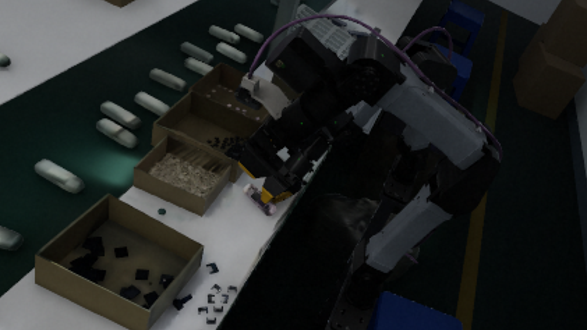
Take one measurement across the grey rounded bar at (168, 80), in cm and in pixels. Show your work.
True size ≈ 10.4 cm
Edge pixels: (150, 72), (186, 88)
Apparent size = √((186 - 150)² + (88 - 72)²) = 39 px
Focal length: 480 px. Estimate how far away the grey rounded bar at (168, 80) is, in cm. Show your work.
Distance from the camera = focal length · true size / apparent size = 480 · 10.4 / 39 = 128.0 cm
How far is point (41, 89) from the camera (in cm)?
116.0
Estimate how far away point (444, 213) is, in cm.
79.0
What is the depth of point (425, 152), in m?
1.26
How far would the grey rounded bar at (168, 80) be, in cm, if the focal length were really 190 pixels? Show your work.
Distance from the camera = focal length · true size / apparent size = 190 · 10.4 / 39 = 50.7 cm
